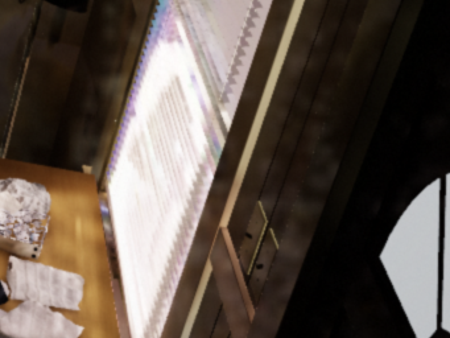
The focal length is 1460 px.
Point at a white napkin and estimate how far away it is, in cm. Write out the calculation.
Location: (28, 280)
Endpoints: (6, 276), (82, 295)
Span in the image = √((82 − 6)² + (295 − 276)²) = 78 px
True span ≈ 18.2 cm
Distance from the camera = focal length × true span ÷ span in the image = 1460 × 18.2 ÷ 78 = 340.7 cm
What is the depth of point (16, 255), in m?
3.49
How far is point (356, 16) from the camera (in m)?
2.34
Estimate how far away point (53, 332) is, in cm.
322.8
